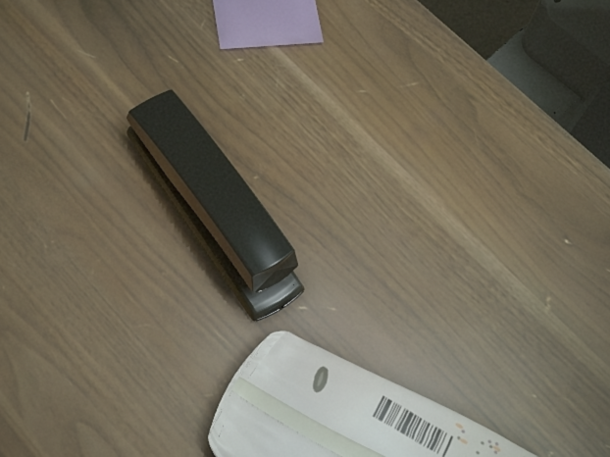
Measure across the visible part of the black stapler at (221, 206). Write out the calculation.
Real size ~ 15.4 cm
Endpoints: (149, 99), (288, 304)
Size in the image = sqrt((288 - 149)**2 + (304 - 99)**2) = 248 px
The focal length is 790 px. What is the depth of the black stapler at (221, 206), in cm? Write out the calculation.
Depth = focal length * real size / size in the image = 790 * 15.4 / 248 = 49.1 cm
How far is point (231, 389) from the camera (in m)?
0.442
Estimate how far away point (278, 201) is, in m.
0.513
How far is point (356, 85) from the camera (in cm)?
55.3
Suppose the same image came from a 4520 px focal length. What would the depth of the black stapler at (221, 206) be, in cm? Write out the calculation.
Depth = focal length * real size / size in the image = 4520 * 15.4 / 248 = 280.7 cm
